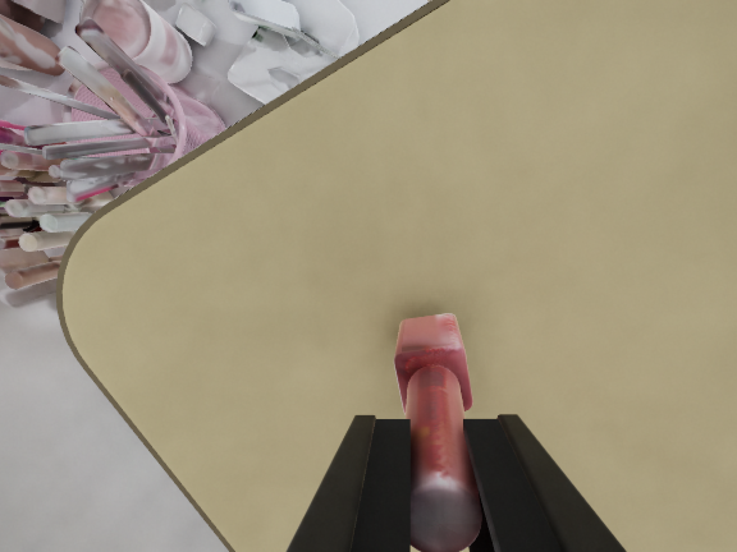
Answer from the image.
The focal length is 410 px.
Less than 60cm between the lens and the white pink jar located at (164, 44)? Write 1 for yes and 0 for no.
1

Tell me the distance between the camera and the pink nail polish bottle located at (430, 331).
12.8cm

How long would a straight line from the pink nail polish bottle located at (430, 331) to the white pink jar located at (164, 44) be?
35.9cm

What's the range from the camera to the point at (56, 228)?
36.0cm

